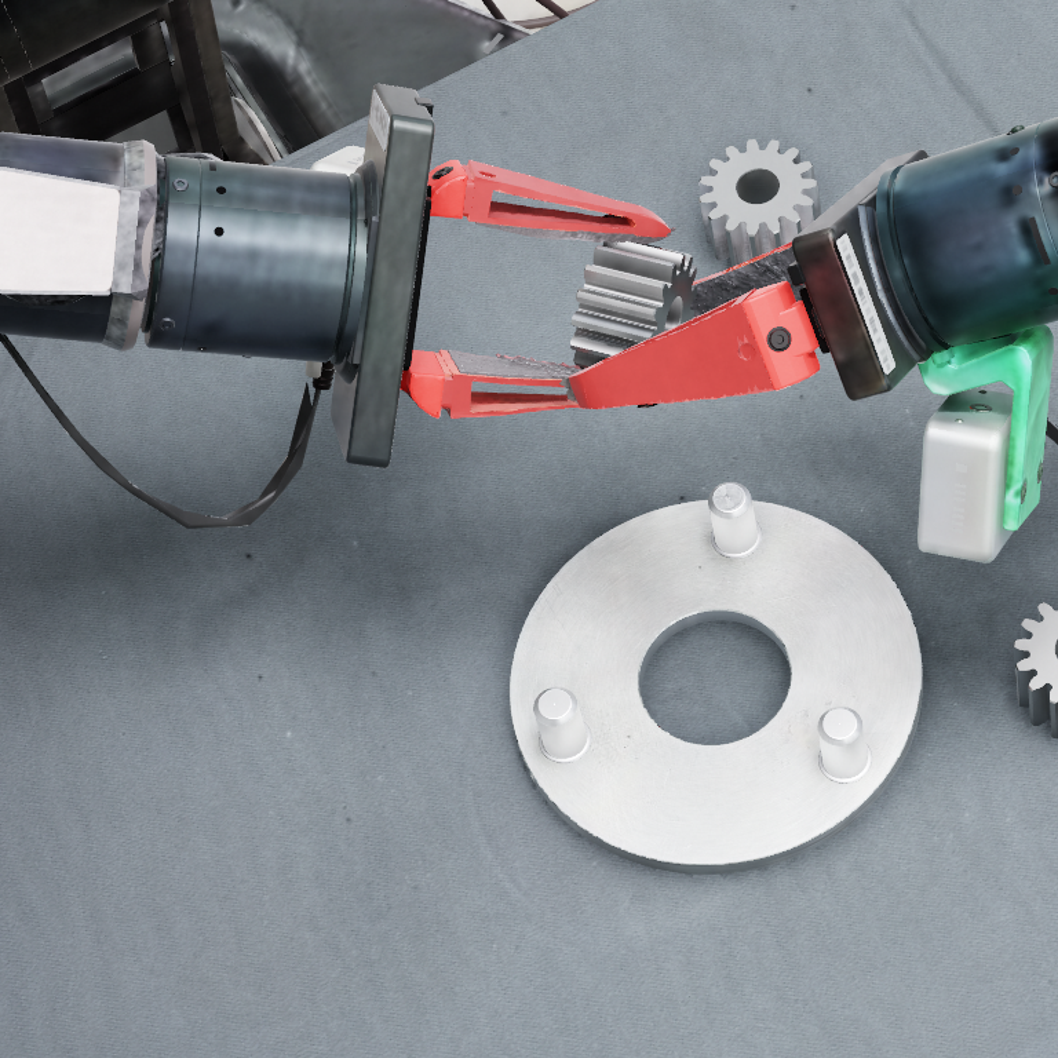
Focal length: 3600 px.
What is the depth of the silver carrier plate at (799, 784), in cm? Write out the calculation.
Actual size ≈ 13.7 cm
Edges: (523, 761), (909, 611)
Apparent size = √((909 − 523)² + (761 − 611)²) = 414 px
Depth = focal length × actual size ÷ apparent size = 3600 × 13.7 ÷ 414 = 119.1 cm
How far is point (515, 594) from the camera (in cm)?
122.5
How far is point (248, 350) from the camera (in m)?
1.073
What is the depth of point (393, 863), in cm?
117.8
